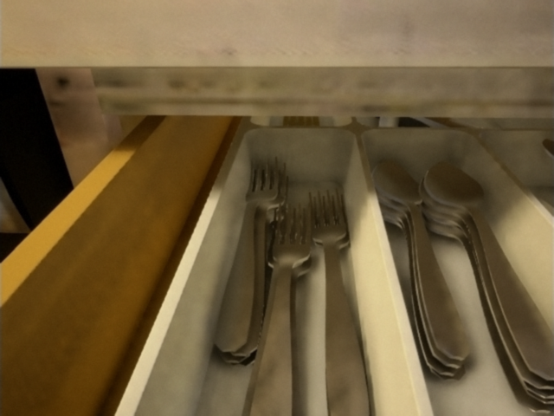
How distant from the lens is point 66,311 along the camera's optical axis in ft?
0.51

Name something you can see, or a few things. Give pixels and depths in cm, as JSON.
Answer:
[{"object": "spoon", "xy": [439, 294], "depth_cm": 20.9}, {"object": "fork", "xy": [344, 390], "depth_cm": 17.5}]

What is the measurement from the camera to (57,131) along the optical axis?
0.751 ft

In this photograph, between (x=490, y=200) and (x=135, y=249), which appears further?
(x=490, y=200)

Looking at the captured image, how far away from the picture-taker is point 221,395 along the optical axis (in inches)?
7.22

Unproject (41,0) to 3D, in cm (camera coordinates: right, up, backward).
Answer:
(-9.5, 8.3, -16.1)

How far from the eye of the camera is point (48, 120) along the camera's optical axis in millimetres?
233

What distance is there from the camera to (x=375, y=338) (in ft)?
0.61

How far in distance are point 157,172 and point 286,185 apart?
11.8 centimetres

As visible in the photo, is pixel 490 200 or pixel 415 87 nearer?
pixel 415 87

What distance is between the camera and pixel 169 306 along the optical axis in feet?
0.54

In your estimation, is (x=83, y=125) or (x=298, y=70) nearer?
(x=298, y=70)

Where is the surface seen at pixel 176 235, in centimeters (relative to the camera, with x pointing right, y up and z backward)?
(-7.3, -2.0, -28.9)

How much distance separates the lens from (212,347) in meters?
0.20

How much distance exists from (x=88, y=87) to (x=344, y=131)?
0.636ft

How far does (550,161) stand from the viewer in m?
0.33

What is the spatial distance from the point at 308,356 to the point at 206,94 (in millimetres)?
145

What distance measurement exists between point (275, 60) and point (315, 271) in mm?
137
